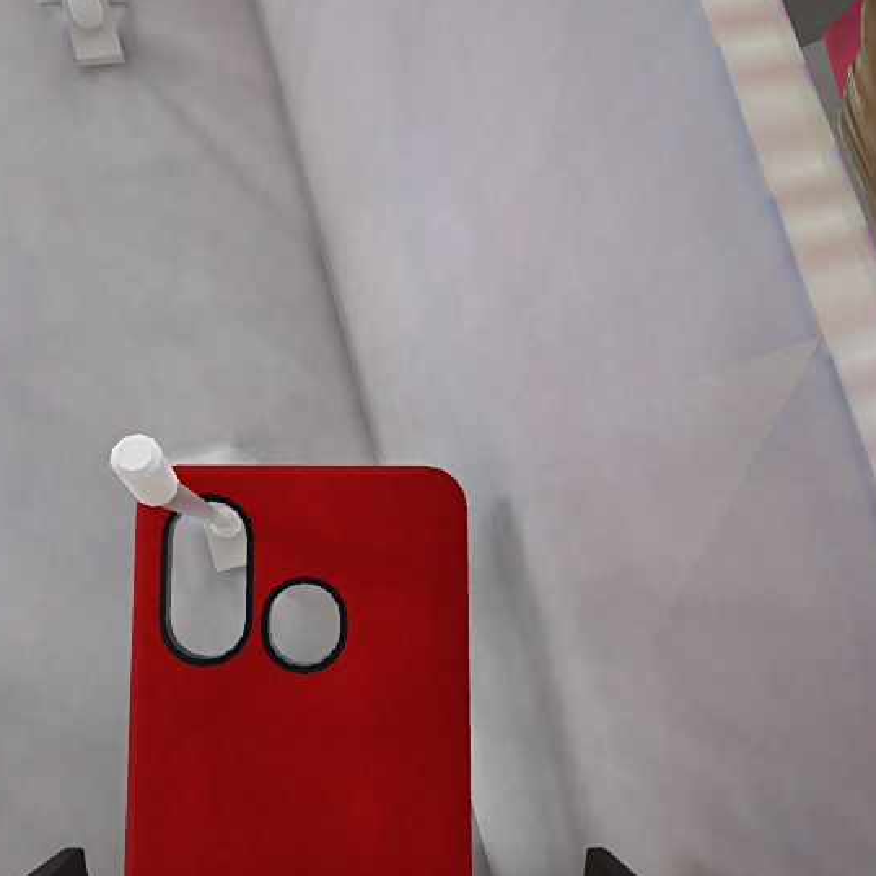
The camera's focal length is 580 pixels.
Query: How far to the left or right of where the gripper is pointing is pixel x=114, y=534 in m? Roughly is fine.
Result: Left: 0.09 m
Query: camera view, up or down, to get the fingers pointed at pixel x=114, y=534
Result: Up
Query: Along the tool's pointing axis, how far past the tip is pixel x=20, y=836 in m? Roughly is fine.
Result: 0.09 m
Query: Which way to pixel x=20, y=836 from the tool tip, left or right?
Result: Left
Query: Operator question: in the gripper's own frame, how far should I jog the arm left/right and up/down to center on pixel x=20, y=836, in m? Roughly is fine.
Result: Left: 0.12 m, down: 0.08 m
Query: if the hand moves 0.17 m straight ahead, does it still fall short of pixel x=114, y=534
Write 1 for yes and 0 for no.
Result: 0
